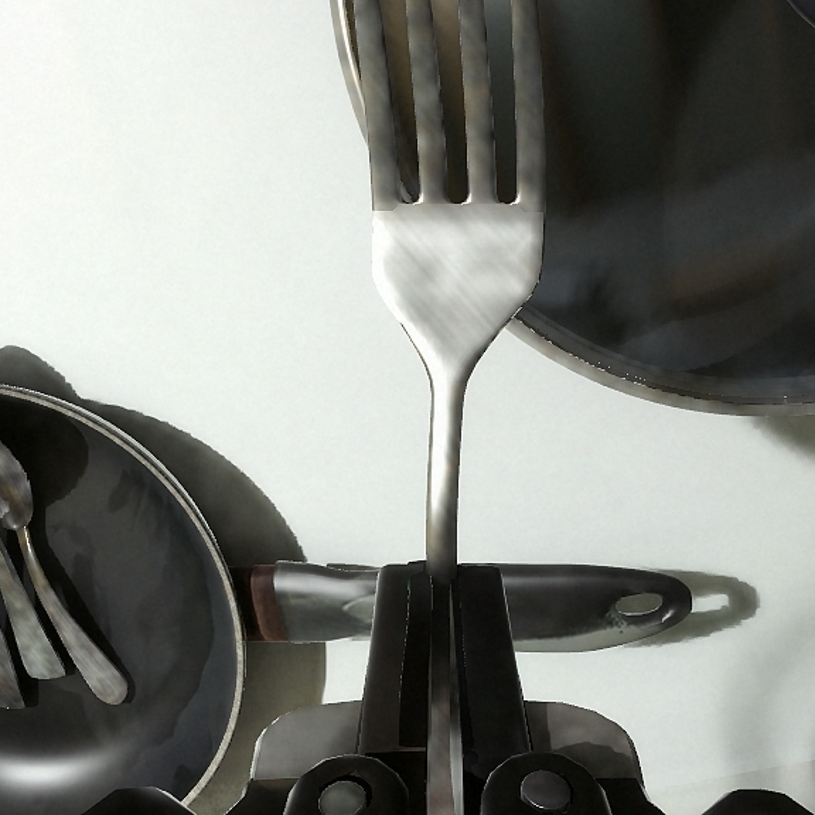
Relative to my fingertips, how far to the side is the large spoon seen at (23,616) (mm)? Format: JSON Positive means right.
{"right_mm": -164}
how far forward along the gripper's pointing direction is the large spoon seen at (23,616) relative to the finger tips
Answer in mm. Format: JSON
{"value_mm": 180}
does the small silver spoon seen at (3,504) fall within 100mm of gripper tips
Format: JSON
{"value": false}
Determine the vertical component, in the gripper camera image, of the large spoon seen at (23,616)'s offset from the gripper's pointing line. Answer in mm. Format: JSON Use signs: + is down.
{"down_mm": 139}
